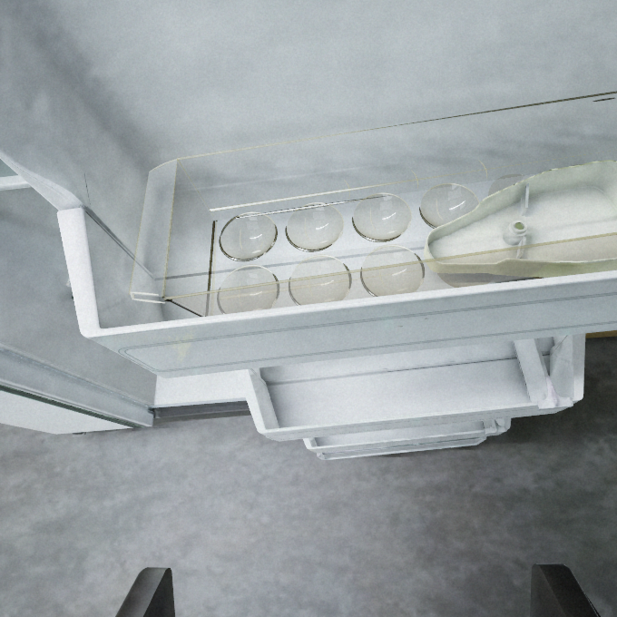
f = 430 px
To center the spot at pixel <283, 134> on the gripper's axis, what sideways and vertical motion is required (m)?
It's 0.053 meters left and 0.152 meters up in the gripper's frame.
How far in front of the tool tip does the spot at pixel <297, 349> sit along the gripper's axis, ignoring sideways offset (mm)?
Around 154 millimeters forward.
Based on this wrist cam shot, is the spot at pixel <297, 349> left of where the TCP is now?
Yes.
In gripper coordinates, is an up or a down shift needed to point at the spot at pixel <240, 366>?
Shift down.
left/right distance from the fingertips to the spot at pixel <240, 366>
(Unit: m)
0.074 meters left, roughly.
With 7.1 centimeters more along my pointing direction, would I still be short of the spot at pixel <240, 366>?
Yes.
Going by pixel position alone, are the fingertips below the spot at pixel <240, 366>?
Yes.
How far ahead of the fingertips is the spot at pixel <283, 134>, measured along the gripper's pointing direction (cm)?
Looks like 24.3 centimeters.
